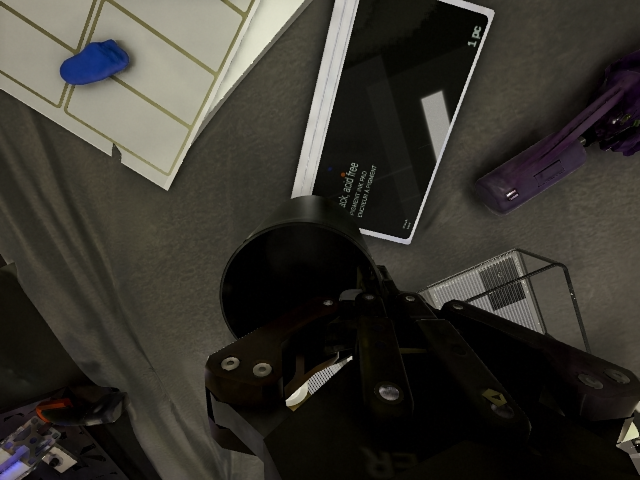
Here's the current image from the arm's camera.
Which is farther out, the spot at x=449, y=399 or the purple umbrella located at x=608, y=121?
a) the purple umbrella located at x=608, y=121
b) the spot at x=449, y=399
a)

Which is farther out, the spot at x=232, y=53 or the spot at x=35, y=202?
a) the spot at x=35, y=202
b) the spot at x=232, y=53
a)

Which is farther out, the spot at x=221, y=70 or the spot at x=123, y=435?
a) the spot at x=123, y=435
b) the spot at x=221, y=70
a)

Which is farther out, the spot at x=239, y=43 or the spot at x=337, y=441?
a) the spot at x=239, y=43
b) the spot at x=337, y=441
a)

